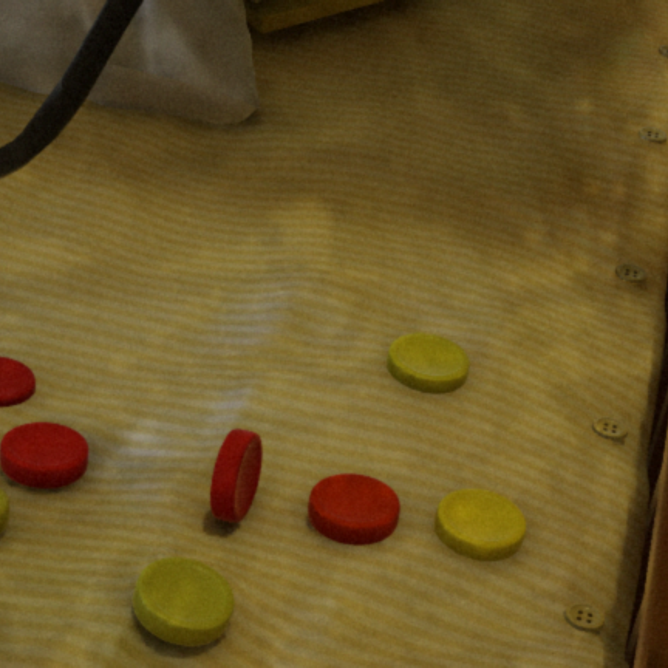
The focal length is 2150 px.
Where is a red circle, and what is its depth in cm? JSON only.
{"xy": [345, 512], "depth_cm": 74.5}
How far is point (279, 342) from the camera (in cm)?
84.9
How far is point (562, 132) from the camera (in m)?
1.02
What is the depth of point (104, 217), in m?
0.92
